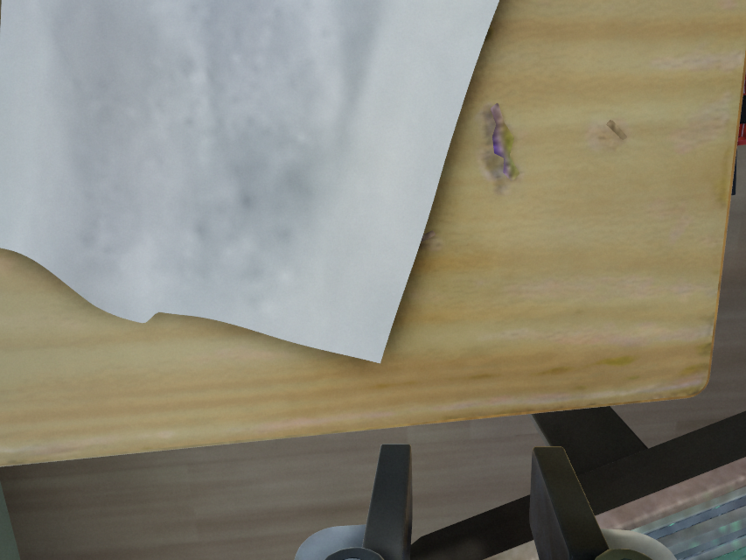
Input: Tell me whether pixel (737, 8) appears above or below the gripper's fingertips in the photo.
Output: Above.
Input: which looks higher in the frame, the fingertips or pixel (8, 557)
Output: The fingertips.
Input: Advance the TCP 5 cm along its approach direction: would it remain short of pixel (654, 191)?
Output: Yes.
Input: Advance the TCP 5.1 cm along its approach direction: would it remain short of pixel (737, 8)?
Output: Yes.
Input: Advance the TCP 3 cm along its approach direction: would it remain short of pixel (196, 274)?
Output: Yes.
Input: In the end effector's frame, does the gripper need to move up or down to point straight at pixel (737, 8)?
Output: Up.
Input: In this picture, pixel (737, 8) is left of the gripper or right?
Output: Right.
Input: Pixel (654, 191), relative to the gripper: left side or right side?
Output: Right.
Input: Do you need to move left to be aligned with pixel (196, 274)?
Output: Yes.
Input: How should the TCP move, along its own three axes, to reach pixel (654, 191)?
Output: Right: 6.9 cm, then up: 6.6 cm, then forward: 7.2 cm.
